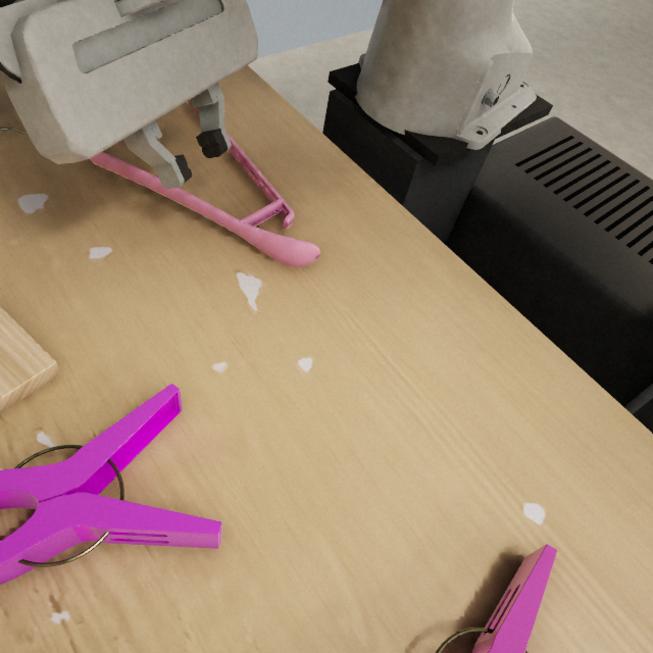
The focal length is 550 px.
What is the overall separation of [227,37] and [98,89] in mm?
129

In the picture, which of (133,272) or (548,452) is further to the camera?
(133,272)

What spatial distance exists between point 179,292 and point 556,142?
24.66 inches

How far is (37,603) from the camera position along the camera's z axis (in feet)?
0.915

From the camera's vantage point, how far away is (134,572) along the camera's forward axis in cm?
29.4

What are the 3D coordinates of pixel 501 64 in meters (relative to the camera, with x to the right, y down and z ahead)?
(0.174, -0.260, 0.552)

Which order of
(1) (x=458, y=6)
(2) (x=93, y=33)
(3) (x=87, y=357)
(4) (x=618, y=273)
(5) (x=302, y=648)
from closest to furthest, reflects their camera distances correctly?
(5) (x=302, y=648)
(2) (x=93, y=33)
(3) (x=87, y=357)
(1) (x=458, y=6)
(4) (x=618, y=273)

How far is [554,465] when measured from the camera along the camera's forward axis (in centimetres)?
37.2

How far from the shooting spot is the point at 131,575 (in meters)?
0.293

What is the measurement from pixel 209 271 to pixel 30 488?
200 millimetres

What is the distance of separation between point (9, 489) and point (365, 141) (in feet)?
1.567

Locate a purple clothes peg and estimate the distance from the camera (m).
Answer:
(104, 517), 0.281 m

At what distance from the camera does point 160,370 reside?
0.369 metres

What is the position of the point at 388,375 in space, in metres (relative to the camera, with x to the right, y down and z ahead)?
(0.044, 0.035, 0.395)

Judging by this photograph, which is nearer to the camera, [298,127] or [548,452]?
[548,452]

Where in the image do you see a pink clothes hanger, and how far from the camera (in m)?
[289,253], 0.430 m

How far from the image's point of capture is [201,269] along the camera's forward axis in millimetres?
427

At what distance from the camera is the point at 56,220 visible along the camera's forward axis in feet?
1.426

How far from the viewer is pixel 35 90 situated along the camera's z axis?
29.2 centimetres
